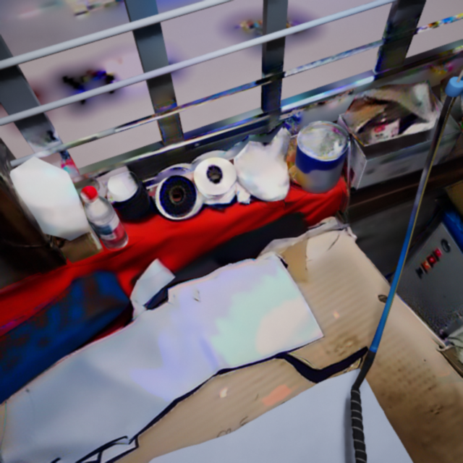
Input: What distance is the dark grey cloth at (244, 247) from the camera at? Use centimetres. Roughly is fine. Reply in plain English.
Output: Estimated at 120 centimetres.
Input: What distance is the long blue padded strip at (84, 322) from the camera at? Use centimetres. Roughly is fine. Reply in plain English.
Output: Estimated at 106 centimetres.
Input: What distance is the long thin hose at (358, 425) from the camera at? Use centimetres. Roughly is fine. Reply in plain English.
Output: Estimated at 87 centimetres.
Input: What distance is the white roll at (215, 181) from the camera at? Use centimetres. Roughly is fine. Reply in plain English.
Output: Estimated at 109 centimetres.
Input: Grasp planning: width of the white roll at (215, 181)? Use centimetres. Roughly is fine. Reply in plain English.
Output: Probably around 10 centimetres.
